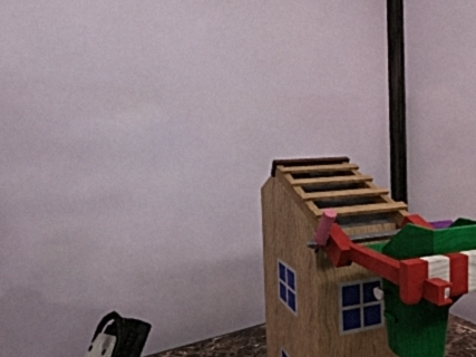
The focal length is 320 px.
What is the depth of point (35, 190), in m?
0.617
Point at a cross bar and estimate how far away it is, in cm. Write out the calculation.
Pixel: (470, 277)
Opposite edges: (466, 251), (472, 292)
Size in the image = sqrt((472 - 466)^2 + (292 - 251)^2) = 41 px
Physical size: about 3.0 cm
Depth = focal length * physical size / size in the image = 320 * 3.0 / 41 = 23.4 cm
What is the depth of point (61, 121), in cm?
63.3
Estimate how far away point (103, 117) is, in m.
0.663
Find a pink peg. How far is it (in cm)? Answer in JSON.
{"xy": [320, 233], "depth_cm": 31.5}
